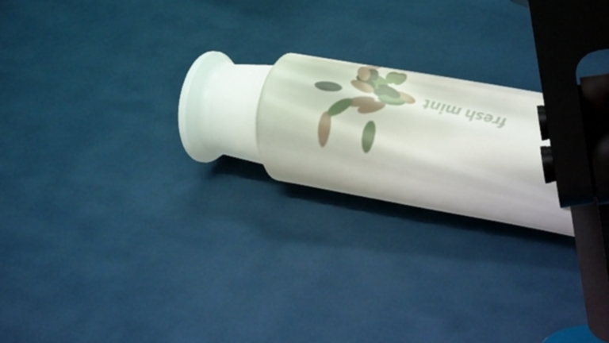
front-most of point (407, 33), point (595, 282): point (595, 282)
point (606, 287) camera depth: 320mm
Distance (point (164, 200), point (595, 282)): 264mm
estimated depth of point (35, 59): 639mm
